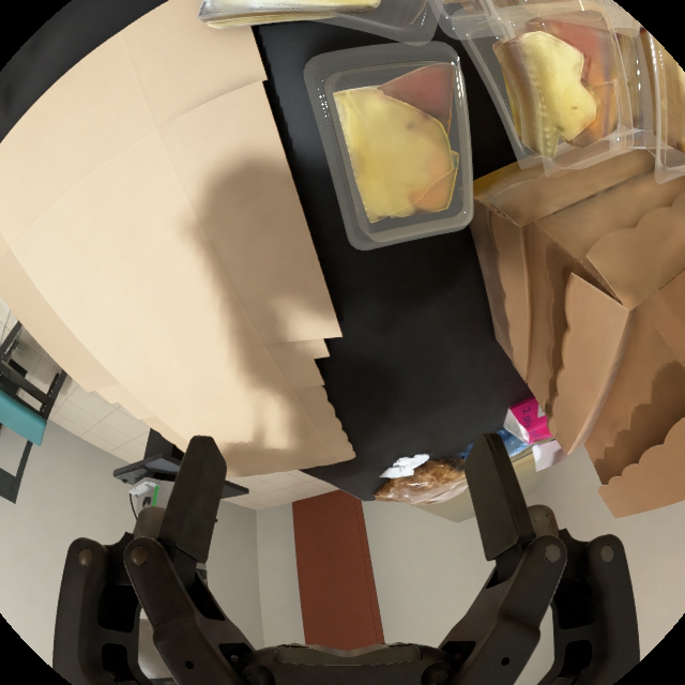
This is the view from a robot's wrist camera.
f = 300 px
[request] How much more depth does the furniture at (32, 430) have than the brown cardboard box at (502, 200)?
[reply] The range offset of the furniture at (32, 430) beyond the brown cardboard box at (502, 200) is 74.4 cm.
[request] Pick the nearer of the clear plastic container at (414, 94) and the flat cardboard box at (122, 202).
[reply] The clear plastic container at (414, 94) and the flat cardboard box at (122, 202) differ in depth, and the closer of them is the clear plastic container.
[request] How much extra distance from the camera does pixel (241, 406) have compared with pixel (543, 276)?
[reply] With pixel (543, 276) set to zero depth, pixel (241, 406) sits at 20.6 cm.
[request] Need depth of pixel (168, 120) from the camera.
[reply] The distance from the camera to pixel (168, 120) comes out to 13.6 cm.
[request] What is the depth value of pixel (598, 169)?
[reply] The depth of pixel (598, 169) is 12.6 cm.
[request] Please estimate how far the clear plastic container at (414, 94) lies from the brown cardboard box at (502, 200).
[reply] The distance from the clear plastic container at (414, 94) to the brown cardboard box at (502, 200) is 8.4 cm.
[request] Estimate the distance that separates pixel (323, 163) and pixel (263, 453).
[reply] distance from pixel (323, 163) to pixel (263, 453) is roughly 43.7 cm
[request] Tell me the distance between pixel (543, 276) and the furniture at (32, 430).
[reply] The distance separating pixel (543, 276) and the furniture at (32, 430) is roughly 192.7 cm.
